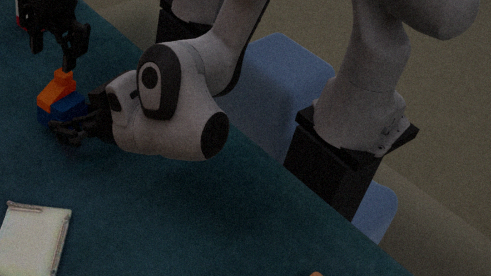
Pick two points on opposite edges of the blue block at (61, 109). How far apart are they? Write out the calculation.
True size ≈ 9.5 cm
Endpoints: (37, 119), (84, 101)
Size in the image = √((84 − 37)² + (119 − 101)²) = 50 px
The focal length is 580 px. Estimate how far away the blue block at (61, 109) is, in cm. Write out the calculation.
Distance = focal length × true size ÷ size in the image = 580 × 9.5 ÷ 50 = 110.2 cm
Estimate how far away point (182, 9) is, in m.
1.413
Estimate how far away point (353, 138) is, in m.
1.128
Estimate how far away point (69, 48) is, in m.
0.953
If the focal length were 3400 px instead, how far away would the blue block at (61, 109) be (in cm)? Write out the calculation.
Distance = focal length × true size ÷ size in the image = 3400 × 9.5 ÷ 50 = 646.0 cm
